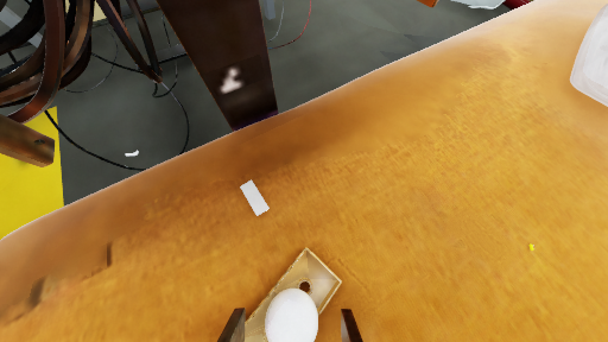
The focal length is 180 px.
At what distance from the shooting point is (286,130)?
233 millimetres

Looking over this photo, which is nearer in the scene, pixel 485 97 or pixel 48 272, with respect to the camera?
pixel 48 272

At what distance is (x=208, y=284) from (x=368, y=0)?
162.0cm

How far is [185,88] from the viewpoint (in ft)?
2.75

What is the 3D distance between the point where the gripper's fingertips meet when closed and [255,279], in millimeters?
45

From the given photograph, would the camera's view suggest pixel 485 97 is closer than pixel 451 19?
Yes

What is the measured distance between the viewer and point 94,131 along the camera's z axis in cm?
73.9

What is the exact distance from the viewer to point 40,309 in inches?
5.80

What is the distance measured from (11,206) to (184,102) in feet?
2.17

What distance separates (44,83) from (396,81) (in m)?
0.33

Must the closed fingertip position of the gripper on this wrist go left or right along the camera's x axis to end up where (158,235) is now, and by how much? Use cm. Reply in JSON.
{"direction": "left", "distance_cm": 12.9}

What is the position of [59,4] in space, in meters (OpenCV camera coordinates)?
(-0.109, -0.075, 0.081)

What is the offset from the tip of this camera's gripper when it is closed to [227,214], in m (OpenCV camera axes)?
(-0.067, -0.061, 0.050)

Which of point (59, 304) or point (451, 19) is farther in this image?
point (451, 19)

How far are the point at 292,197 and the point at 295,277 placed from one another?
7.1 centimetres

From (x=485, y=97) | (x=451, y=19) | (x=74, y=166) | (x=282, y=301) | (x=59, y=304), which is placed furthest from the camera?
(x=451, y=19)

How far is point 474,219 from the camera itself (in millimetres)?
180

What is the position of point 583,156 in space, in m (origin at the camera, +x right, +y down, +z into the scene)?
(0.322, -0.017, 0.207)

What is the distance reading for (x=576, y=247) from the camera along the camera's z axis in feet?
0.57

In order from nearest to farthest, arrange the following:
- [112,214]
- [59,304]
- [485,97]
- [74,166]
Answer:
1. [59,304]
2. [112,214]
3. [485,97]
4. [74,166]

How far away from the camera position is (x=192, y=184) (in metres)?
0.20

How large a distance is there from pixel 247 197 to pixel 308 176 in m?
0.07

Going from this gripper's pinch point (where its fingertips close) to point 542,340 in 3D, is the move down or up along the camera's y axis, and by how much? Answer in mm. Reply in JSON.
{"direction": "down", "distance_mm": 34}

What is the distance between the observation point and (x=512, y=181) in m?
0.20

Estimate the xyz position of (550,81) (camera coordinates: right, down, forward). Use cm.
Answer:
(34.0, -12.4, 24.8)

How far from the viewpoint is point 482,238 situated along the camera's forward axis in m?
0.17

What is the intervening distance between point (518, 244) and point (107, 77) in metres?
1.43
